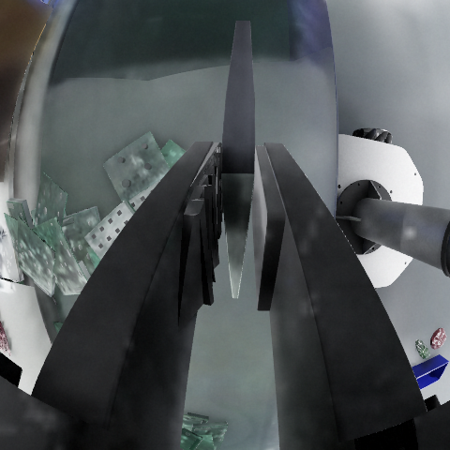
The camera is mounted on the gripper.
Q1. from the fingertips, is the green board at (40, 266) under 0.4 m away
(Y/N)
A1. Y

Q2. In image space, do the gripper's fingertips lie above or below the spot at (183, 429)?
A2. above

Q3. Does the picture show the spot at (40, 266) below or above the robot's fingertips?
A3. below

